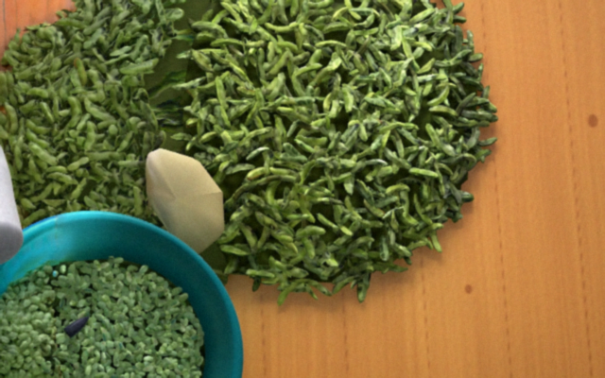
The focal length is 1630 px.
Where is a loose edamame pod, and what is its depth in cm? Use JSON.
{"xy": [89, 136], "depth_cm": 248.0}
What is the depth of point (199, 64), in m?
2.509
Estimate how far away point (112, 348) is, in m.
2.453
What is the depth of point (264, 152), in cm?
249.8
